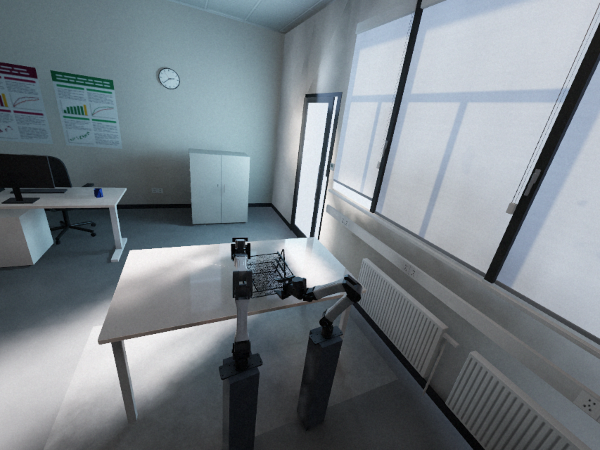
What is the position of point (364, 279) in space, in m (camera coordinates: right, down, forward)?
(0.664, 0.561, 2.592)

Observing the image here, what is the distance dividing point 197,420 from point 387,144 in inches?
99.35

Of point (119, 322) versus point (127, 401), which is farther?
point (127, 401)

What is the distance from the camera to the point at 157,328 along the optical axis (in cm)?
143.8

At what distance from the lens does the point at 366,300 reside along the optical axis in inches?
101.36

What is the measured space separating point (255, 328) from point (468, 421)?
5.780ft

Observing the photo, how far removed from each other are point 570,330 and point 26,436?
300.2 cm

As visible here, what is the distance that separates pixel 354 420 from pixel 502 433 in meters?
0.88

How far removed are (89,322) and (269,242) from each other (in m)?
1.70

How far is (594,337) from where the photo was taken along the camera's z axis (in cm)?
110.3

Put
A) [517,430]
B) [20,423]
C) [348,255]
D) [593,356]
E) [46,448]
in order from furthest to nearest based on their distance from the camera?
[348,255], [20,423], [46,448], [517,430], [593,356]

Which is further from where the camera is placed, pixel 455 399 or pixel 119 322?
pixel 455 399

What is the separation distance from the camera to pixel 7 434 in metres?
1.57

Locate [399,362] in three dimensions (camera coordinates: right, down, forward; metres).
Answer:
(0.904, 1.236, 2.256)

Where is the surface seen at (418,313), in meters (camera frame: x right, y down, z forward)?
(0.933, 0.691, 1.953)

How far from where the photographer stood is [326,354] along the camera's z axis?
145.5 centimetres

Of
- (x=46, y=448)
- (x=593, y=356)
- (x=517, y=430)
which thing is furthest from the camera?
(x=46, y=448)

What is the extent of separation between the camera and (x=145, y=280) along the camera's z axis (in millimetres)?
1801

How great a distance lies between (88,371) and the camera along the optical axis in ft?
6.41

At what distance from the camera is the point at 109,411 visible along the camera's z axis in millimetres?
1719

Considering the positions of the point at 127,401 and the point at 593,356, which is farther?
the point at 127,401

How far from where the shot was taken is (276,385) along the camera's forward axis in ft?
6.45

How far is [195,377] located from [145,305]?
2.559 ft
